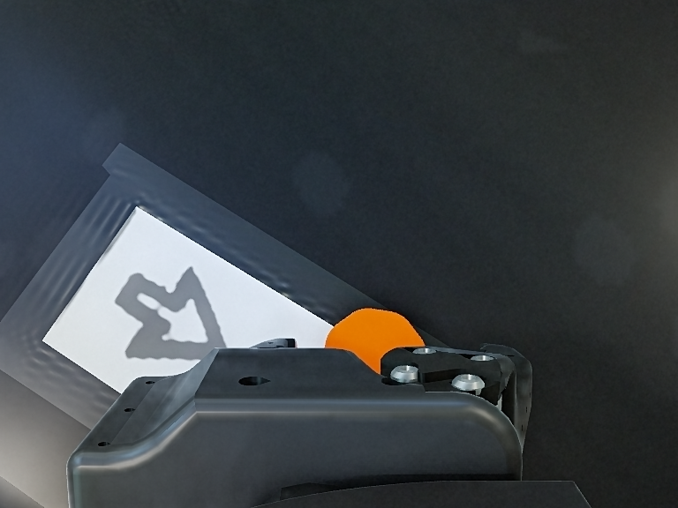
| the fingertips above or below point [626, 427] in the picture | Above |
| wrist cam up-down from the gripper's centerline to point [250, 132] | Up 6.0 cm |
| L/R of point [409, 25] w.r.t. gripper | Right |
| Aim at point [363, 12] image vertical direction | Up |
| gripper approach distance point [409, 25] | 7.9 cm |
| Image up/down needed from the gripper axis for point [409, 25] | Up |
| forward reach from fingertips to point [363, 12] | 8.2 cm |
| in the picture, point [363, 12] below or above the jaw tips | Above |
